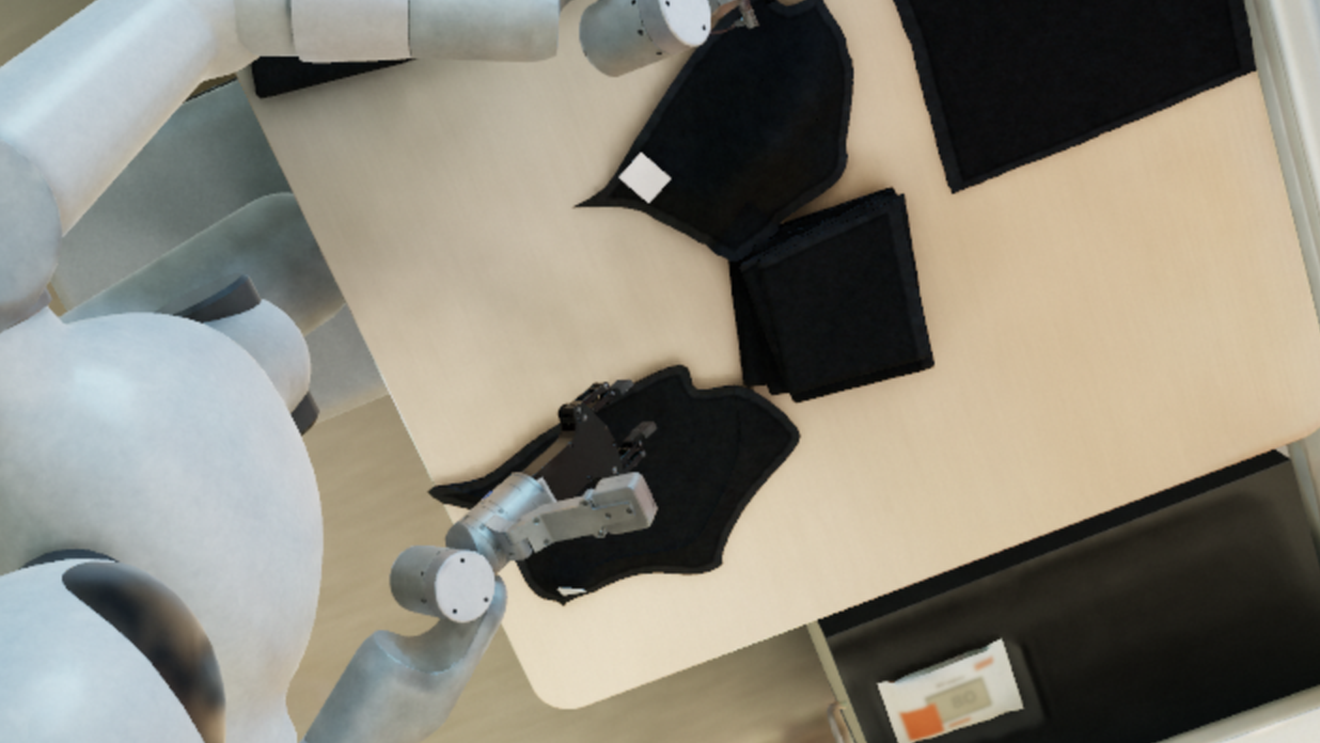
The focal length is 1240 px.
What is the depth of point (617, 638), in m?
1.34
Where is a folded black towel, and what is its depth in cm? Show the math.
Position in the image: (854, 326)
Endpoints: (763, 328), (913, 272)
Size in pixels = √((913 - 763)² + (328 - 272)²) = 160 px
True size ≈ 15.3 cm
Distance from the camera = focal length × true size / size in pixels = 1240 × 15.3 / 160 = 118.6 cm
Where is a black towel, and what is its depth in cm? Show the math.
Position in the image: (730, 123)
Endpoints: (676, 230), (838, 22)
Size in pixels = √((838 - 676)² + (230 - 22)²) = 264 px
True size ≈ 24.8 cm
Distance from the camera = focal length × true size / size in pixels = 1240 × 24.8 / 264 = 116.5 cm
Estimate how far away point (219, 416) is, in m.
0.77
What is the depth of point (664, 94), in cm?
117.5
